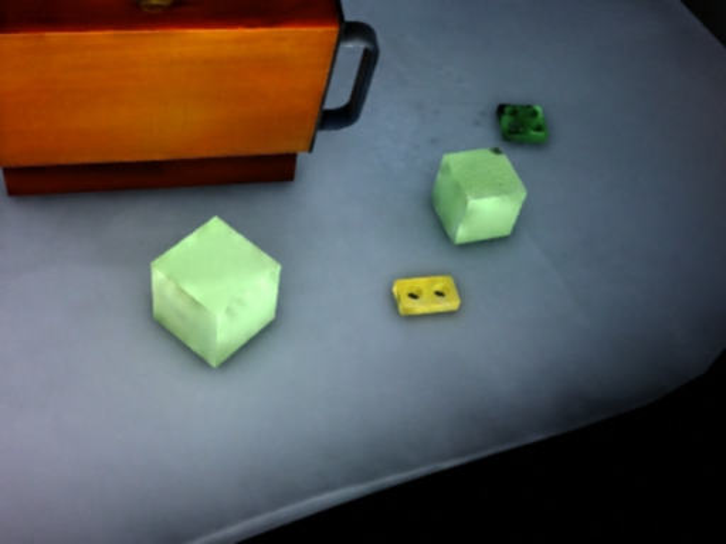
Input: What's the camera depth reading for the green cube at (207, 303) in inches?
Output: 22.6
Input: What is the longest measurement of the yellow block at (401, 288) in inches?
Output: 1.8
Input: Please compute the straight-line distance between the yellow block at (401, 288) and the green block at (477, 183). Measure in inches.
Output: 3.9
Input: Estimate the distance from the camera to the yellow block at (401, 288). Measure in inches.
Output: 26.4
